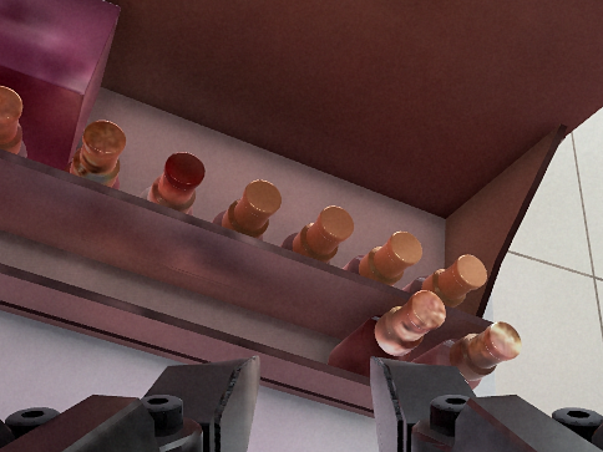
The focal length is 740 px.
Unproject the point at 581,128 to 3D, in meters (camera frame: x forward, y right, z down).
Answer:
(1.713, 0.656, -0.228)

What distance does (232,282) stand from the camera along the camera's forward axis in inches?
9.88

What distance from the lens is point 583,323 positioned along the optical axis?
1.422 m

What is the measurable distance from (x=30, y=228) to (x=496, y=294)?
1221mm

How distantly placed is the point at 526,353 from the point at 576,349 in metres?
0.122

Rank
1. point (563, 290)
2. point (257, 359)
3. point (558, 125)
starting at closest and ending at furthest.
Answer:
point (257, 359) → point (558, 125) → point (563, 290)

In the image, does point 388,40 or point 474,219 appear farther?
point 474,219

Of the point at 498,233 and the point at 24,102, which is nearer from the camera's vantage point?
the point at 24,102

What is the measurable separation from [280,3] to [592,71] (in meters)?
0.105

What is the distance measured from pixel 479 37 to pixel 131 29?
0.392 ft

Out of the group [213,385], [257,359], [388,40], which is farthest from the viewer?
[388,40]

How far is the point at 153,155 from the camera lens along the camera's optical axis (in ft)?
0.932

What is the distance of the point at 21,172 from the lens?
0.213 metres

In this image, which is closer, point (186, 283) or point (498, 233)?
point (186, 283)

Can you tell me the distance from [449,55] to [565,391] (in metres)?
1.212

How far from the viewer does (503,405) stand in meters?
0.071

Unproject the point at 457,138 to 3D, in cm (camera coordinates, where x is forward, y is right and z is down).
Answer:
(28.1, 6.0, -3.3)

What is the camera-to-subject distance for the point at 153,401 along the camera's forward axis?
0.086 metres

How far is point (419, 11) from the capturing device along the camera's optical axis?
9.17 inches

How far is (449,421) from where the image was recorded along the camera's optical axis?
8.2cm

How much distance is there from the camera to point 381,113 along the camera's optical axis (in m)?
0.276

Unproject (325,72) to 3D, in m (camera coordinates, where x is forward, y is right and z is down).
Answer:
(0.263, 0.009, -0.055)

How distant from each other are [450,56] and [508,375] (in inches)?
44.77
